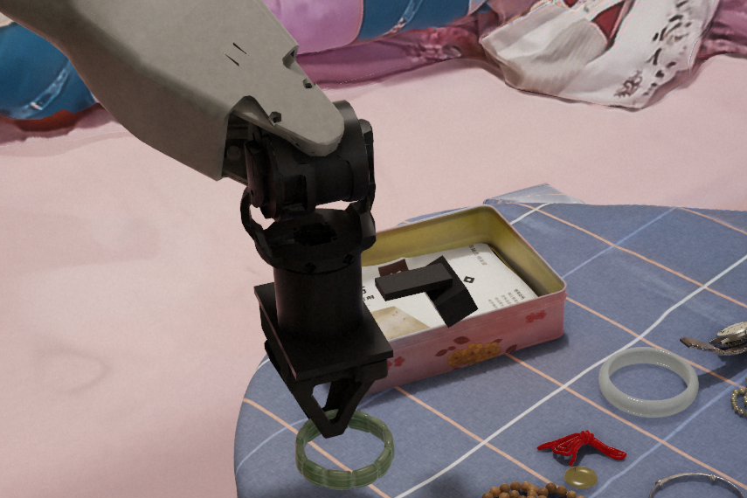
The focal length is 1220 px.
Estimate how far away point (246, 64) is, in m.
0.699
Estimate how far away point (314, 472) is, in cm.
81.6
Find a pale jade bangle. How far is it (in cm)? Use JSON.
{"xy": [661, 410], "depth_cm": 91.9}
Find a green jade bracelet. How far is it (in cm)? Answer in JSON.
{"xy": [335, 478], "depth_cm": 81.2}
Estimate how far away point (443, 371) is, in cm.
98.6
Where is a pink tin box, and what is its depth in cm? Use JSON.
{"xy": [459, 340], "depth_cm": 97.4}
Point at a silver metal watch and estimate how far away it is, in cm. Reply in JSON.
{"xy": [731, 333], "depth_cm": 97.2}
